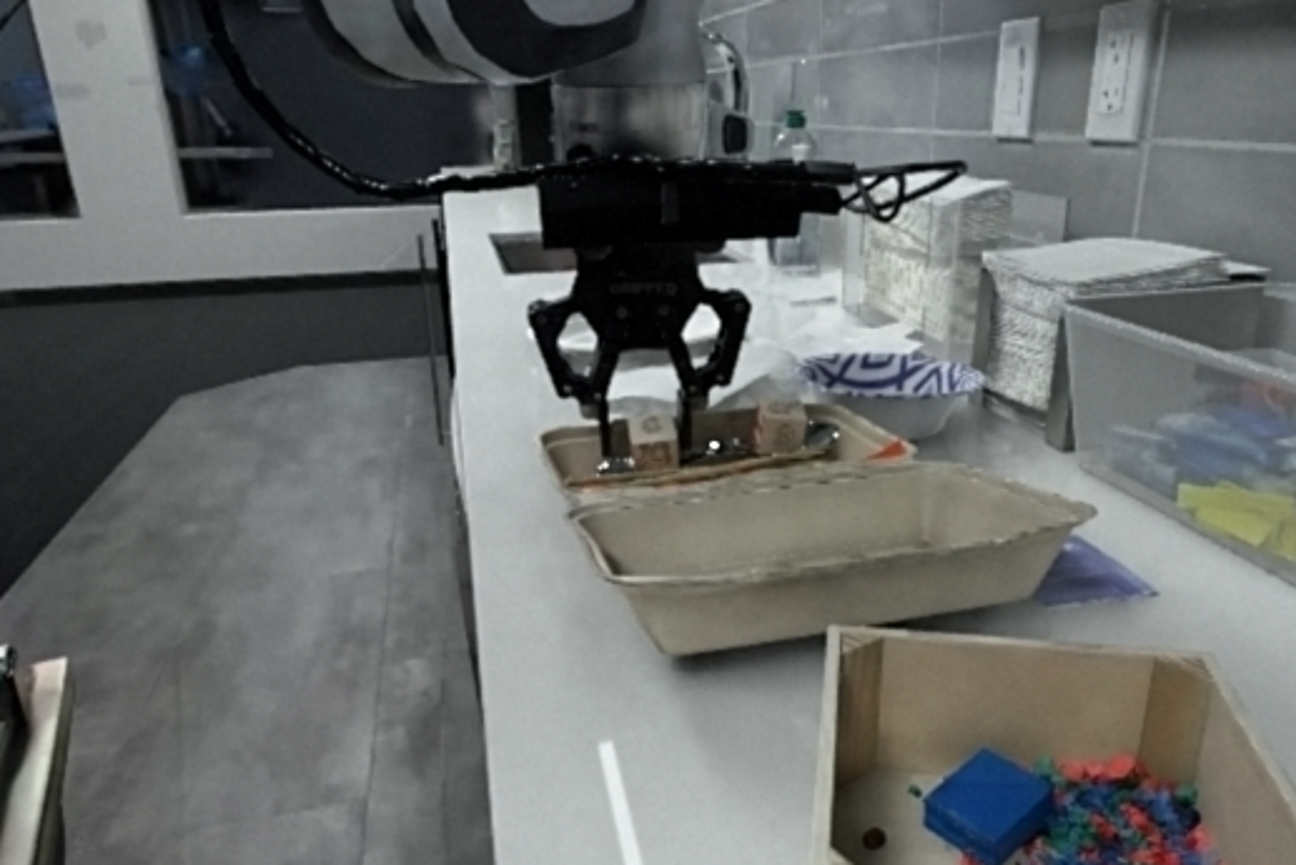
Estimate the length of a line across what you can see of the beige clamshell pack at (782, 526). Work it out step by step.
True size ≈ 25.5 cm
Opposite edges: (581, 544), (1077, 500)
Size in pixels = √((1077 − 581)² + (544 − 500)²) = 498 px
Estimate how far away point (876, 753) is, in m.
0.364
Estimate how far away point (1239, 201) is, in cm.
74.7
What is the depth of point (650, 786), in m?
0.368
